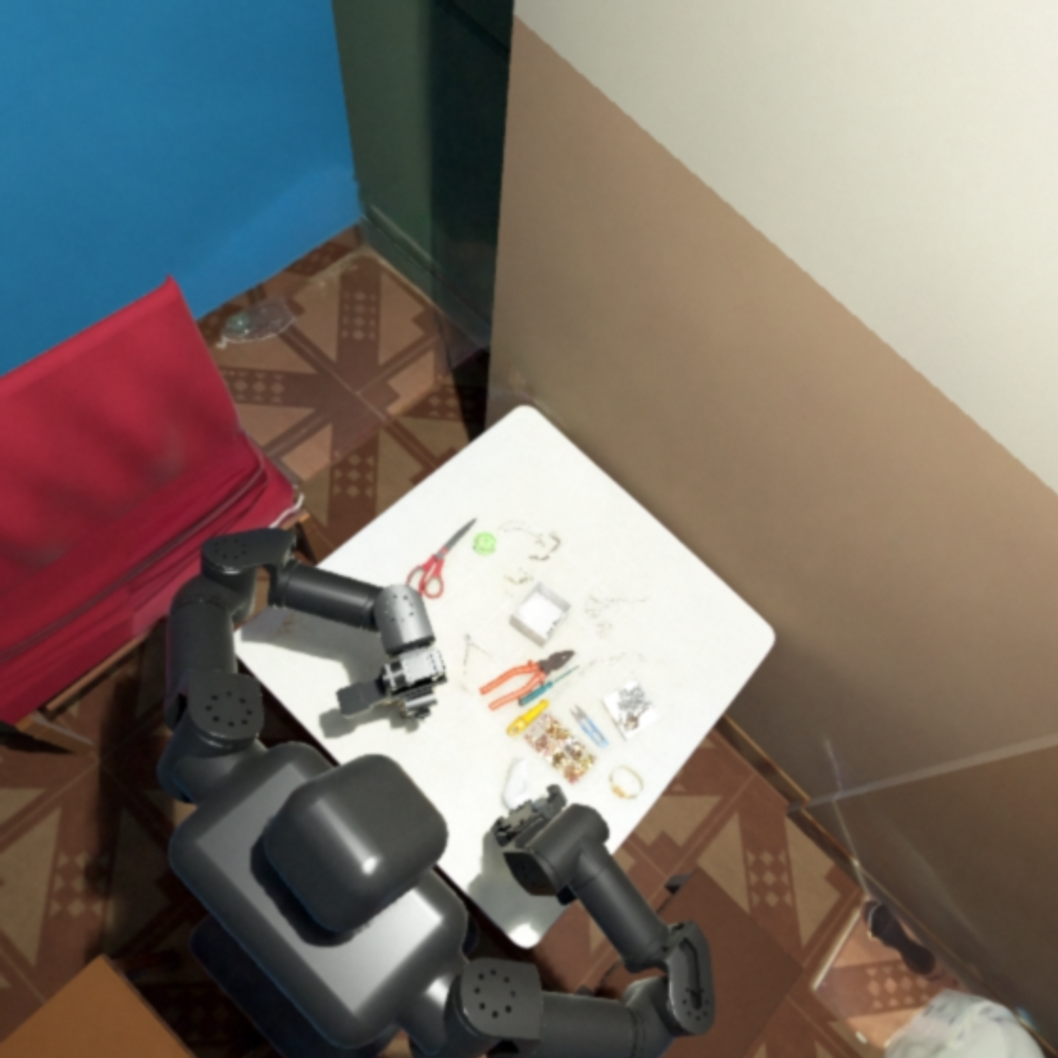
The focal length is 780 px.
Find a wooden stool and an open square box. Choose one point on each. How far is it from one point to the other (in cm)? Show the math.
Wooden stool: at (108, 1047), depth: about 143.1 cm
Open square box: at (540, 608), depth: about 160.9 cm
Difference in the image plane: about 111.9 cm
Depth difference = 160.9 - 143.1 = 17.8 cm
Distance = sqrt(difference in the image plane^2 + depth difference^2) = sqrt(111.9^2 + 17.8^2) = 113.3 cm
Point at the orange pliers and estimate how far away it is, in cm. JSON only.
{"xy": [559, 662], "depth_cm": 155.9}
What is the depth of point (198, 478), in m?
1.61
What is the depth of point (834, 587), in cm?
144.9
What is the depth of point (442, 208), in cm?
222.7
